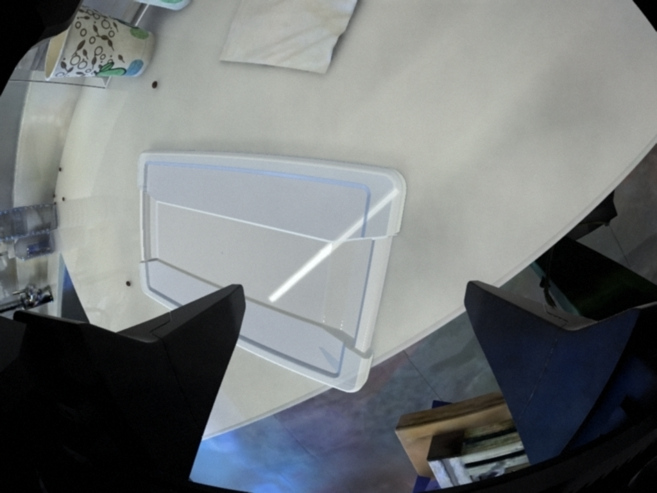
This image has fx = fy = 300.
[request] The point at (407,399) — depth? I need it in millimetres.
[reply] The point at (407,399) lies at roughly 1160 mm from the camera.
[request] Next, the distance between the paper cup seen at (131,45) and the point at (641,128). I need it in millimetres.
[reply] The estimated distance from the point at (641,128) to the paper cup seen at (131,45) is 443 mm.
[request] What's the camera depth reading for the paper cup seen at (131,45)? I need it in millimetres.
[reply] From the lens, the paper cup seen at (131,45) is about 222 mm away.
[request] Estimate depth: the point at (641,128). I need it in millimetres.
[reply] From where the picture was taken, the point at (641,128) is about 102 mm away.
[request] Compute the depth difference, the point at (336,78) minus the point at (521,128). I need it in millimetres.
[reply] Taking the point at (521,128) as the reference, the point at (336,78) is farther away by 40 mm.
